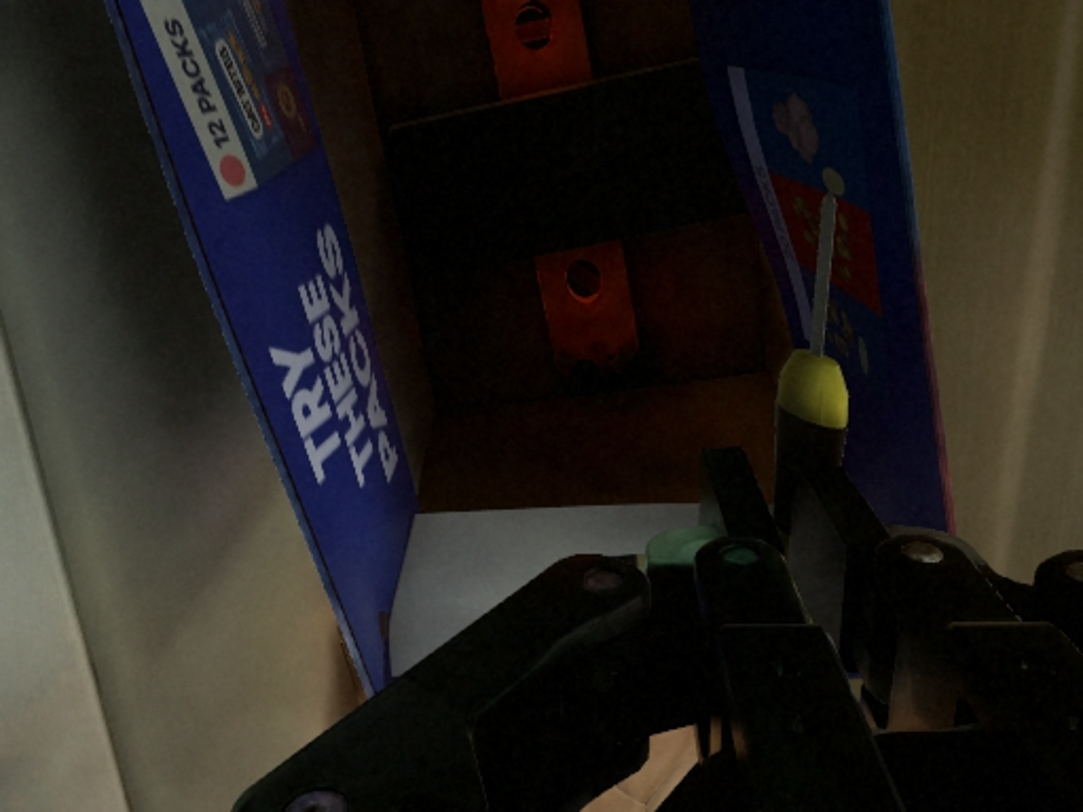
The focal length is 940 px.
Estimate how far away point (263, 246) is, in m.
0.235
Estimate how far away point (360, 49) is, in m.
0.409
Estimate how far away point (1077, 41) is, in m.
0.404
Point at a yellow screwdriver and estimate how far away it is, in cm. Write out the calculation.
Pixel: (802, 423)
Edges: (780, 373), (843, 377)
Size in pixels = √((843 − 780)² + (377 − 373)²) = 63 px
Actual size ≈ 1.1 cm
Distance = focal length × actual size / size in pixels = 940 × 1.1 / 63 = 16.4 cm
